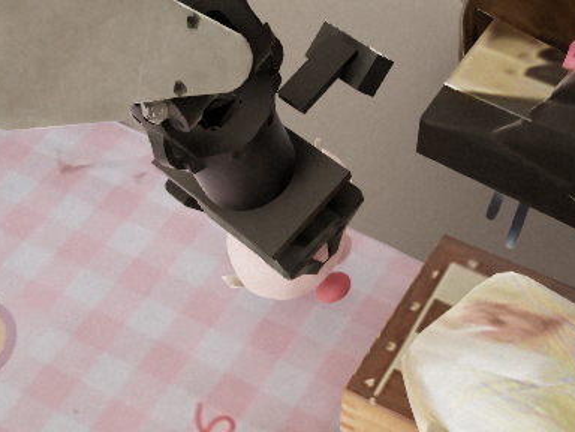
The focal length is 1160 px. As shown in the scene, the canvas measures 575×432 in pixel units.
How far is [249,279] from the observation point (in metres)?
0.73

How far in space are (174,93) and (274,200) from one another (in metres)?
0.15

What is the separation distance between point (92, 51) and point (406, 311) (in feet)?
1.04

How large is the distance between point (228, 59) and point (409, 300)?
26.9 cm

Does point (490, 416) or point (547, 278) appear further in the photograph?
point (547, 278)

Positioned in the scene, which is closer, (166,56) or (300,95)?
(166,56)

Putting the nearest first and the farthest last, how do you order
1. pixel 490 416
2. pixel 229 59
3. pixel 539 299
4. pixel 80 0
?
pixel 80 0 < pixel 229 59 < pixel 490 416 < pixel 539 299

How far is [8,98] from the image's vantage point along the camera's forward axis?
1.568 ft

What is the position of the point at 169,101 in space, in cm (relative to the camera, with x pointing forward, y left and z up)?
(53.8, 5.4, 5.3)

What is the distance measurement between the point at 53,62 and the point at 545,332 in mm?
300

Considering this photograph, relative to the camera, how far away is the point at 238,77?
1.745 ft

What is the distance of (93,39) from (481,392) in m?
0.27

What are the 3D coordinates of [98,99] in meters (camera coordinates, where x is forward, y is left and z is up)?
(0.499, 0.081, 0.050)

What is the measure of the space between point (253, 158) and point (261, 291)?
0.473 feet

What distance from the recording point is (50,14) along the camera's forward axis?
1.568 ft

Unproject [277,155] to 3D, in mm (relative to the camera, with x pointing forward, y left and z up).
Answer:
(630, 5, 33)

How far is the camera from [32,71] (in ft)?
1.58

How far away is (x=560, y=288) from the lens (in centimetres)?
75.1

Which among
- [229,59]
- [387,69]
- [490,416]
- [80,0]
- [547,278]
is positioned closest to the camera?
[80,0]

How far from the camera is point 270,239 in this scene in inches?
25.27

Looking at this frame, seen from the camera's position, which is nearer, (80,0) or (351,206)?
(80,0)

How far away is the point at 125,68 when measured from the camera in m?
0.50

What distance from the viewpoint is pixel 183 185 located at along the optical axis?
0.67 metres
